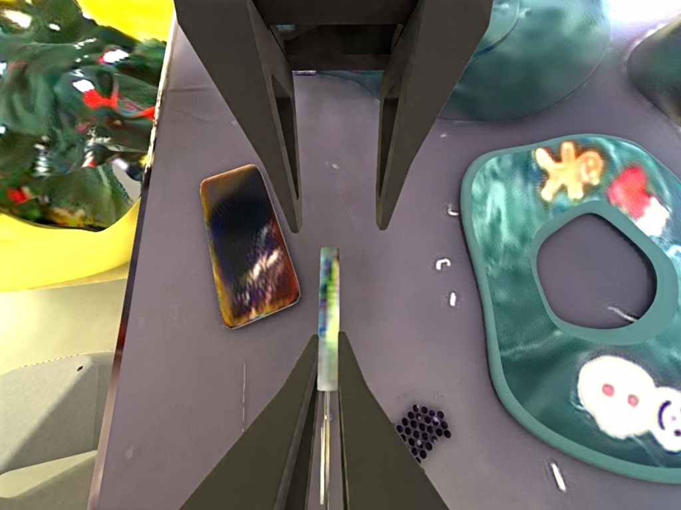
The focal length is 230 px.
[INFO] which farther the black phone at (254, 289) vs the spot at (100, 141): the spot at (100, 141)
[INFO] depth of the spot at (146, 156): 620 mm
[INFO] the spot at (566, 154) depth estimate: 256 mm
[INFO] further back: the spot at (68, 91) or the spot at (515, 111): the spot at (68, 91)
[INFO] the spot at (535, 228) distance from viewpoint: 232 mm
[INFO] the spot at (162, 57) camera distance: 848 mm
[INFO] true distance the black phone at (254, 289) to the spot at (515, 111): 364 mm
